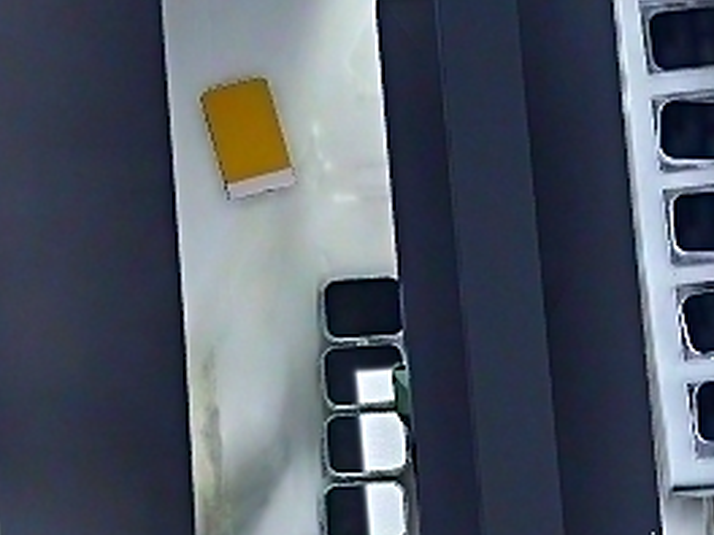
Give the depth of the flat yellow-orange block seen at column 258, row 147 relative to the camera. Report lengths in centimeters. Reply in plain English. The range from the camera to the flat yellow-orange block seen at column 258, row 147 is 390 cm.
How much distance lies between the flat yellow-orange block seen at column 258, row 147 and the surface at column 204, row 271, point to point? Report lengths in centimeters. Reply in plain English. The flat yellow-orange block seen at column 258, row 147 and the surface at column 204, row 271 are 8 cm apart.
Distance of the surface at column 204, row 271 from the lens? Report lengths in centimeters. Reply in plain English. Along the camera's viewing axis, the surface at column 204, row 271 is 389 cm out.
From the camera, how far is the surface at column 201, row 22? Report lengths in centimeters. Reply in plain English. Looking through the camera, the surface at column 201, row 22 is about 392 cm away.
